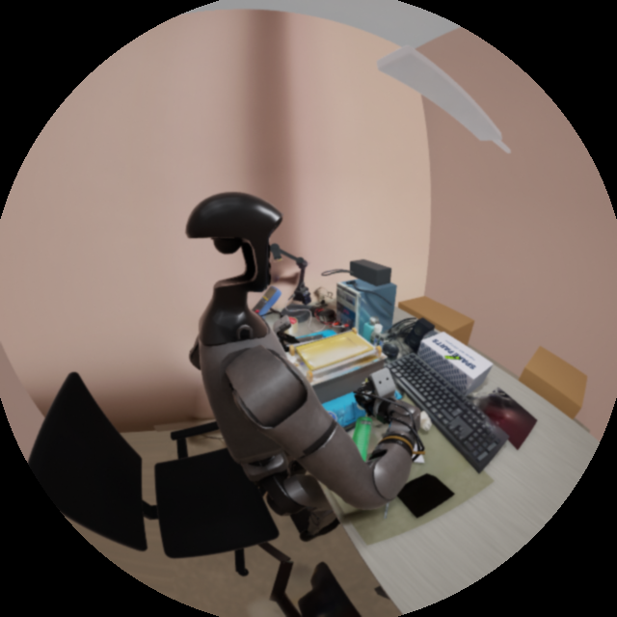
Operator: Is distance camera to the point at <417, 502> smaller than 10 cm?
Robot: No.
Operator: how far away is the point at <228, 308> from the camera in this shot
[centimeters] Digits only.
Robot: 29.6
Operator: Does the olive desk mat @ <452, 461> sit beyond the 82 cm mark from the camera?
Robot: No.
Operator: In three-dimensional space, how far apart are the black keyboard @ <440, 392> and the olive desk mat @ <452, 461>? [centimeters] Digits only.
Robot: 21.7
